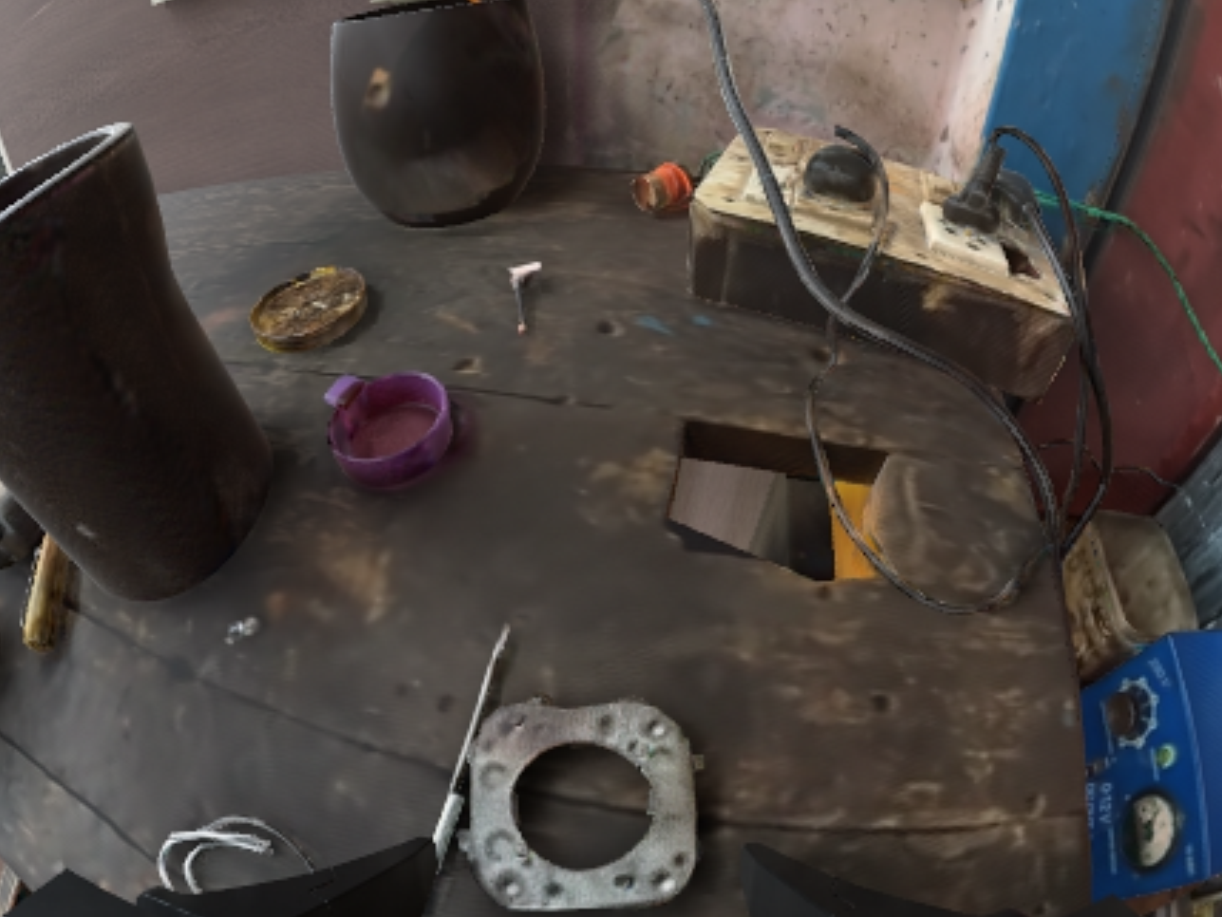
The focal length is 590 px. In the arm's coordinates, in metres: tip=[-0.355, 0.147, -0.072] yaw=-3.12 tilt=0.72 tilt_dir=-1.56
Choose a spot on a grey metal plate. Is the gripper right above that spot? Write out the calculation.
Grey metal plate: pixel (491, 787)
Spot straight below the gripper: (589, 862)
Offset right in the image ≈ -0.028 m
Offset up in the image ≈ 0.020 m
Image right, in the arm's axes = (cos(yaw), sin(yaw)) = (cos(-3.12), sin(-3.12)) = (-1.000, -0.022)
Image up, in the arm's axes = (-sin(yaw), cos(yaw)) = (0.022, -1.000)
Move = offset right * image right + offset up * image up = -0.028 * (-1.000, -0.022) + 0.020 * (0.022, -1.000) = (0.028, -0.019) m
New position = tip + move = (-0.355, 0.147) + (0.028, -0.019) = (-0.327, 0.128) m
Length of the move = sqrt(0.028^2 + (-0.019)^2) = 0.034 m
Lined up (within 0.02 m)? 0.034 >= 0.02, so no
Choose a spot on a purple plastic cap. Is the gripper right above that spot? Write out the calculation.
Purple plastic cap: pixel (385, 451)
Spot straight below the gripper: (589, 862)
Offset right in the image ≈ -0.091 m
Offset up in the image ≈ 0.153 m
Image right, in the arm's axes = (cos(yaw), sin(yaw)) = (cos(-3.12), sin(-3.12)) = (-1.000, -0.022)
Image up, in the arm's axes = (-sin(yaw), cos(yaw)) = (0.022, -1.000)
Move = offset right * image right + offset up * image up = -0.091 * (-1.000, -0.022) + 0.153 * (0.022, -1.000) = (0.094, -0.151) m
New position = tip + move = (-0.355, 0.147) + (0.094, -0.151) = (-0.261, -0.004) m
Length of the move = sqrt(0.094^2 + (-0.151)^2) = 0.178 m
Lined up (within 0.02 m)? 0.178 >= 0.02, so no
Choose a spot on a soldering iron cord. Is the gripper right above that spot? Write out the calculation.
Soldering iron cord: pixel (773, 186)
Spot straight below the gripper: (589, 862)
Offset right in the image ≈ 0.074 m
Offset up in the image ≈ 0.232 m
Image right, in the arm's axes = (cos(yaw), sin(yaw)) = (cos(-3.12), sin(-3.12)) = (-1.000, -0.022)
Image up, in the arm's axes = (-sin(yaw), cos(yaw)) = (0.022, -1.000)
Move = offset right * image right + offset up * image up = 0.074 * (-1.000, -0.022) + 0.232 * (0.022, -1.000) = (-0.069, -0.234) m
New position = tip + move = (-0.355, 0.147) + (-0.069, -0.234) = (-0.424, -0.087) m
Length of the move = sqrt((-0.069)^2 + (-0.234)^2) = 0.244 m
Lined up (within 0.02 m)? 0.244 >= 0.02, so no
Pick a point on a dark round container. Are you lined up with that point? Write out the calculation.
Dark round container: pixel (440, 123)
Spot straight below the gripper: (589, 862)
Offset right in the image ≈ -0.100 m
Offset up in the image ≈ 0.348 m
Image right, in the arm's axes = (cos(yaw), sin(yaw)) = (cos(-3.12), sin(-3.12)) = (-1.000, -0.022)
Image up, in the arm's axes = (-sin(yaw), cos(yaw)) = (0.022, -1.000)
Move = offset right * image right + offset up * image up = -0.100 * (-1.000, -0.022) + 0.348 * (0.022, -1.000) = (0.108, -0.346) m
New position = tip + move = (-0.355, 0.147) + (0.108, -0.346) = (-0.247, -0.199) m
Length of the move = sqrt(0.108^2 + (-0.346)^2) = 0.362 m
Lined up (within 0.02 m)? 0.362 >= 0.02, so no
